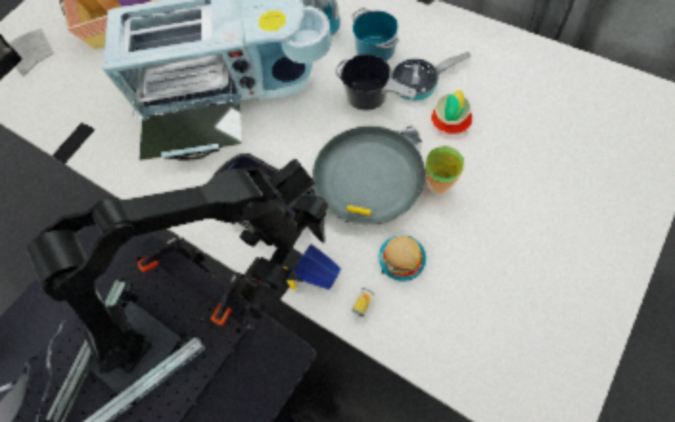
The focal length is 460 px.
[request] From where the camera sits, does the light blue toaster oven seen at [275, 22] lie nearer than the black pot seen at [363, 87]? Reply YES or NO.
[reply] YES
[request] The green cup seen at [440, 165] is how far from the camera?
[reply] about 1.006m
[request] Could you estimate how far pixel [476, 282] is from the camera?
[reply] about 0.926m
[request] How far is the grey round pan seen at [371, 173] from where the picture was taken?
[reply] about 1.046m
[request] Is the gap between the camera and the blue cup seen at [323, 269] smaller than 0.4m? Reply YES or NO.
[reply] NO
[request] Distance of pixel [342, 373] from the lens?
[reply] about 1.581m
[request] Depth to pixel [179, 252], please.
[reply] about 1.007m
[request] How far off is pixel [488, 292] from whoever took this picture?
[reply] about 0.916m
